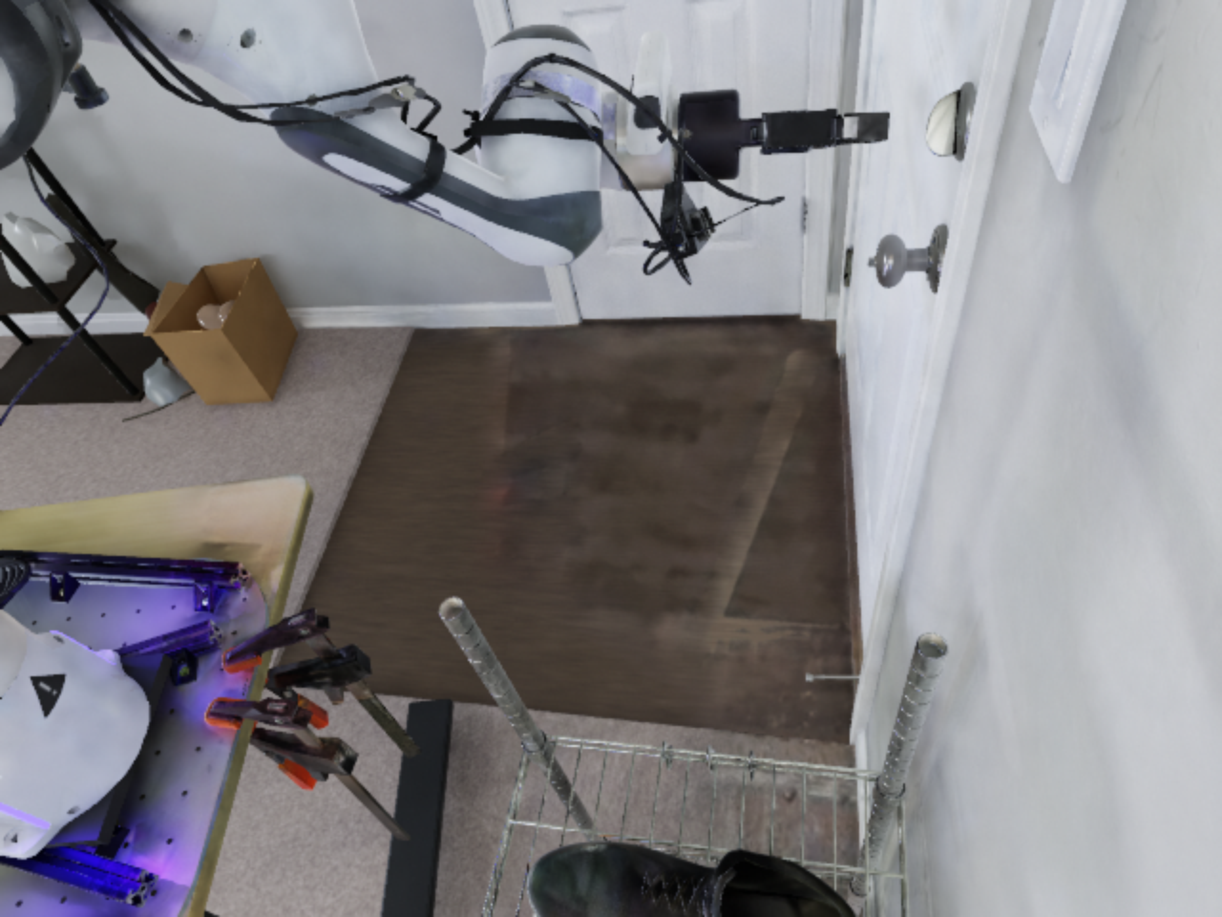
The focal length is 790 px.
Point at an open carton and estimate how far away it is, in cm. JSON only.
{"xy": [222, 350], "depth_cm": 211.3}
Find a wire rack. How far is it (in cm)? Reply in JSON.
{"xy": [535, 749], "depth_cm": 88.2}
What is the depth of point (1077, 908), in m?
0.40
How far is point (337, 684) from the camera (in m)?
0.87
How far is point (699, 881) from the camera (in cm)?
69.2
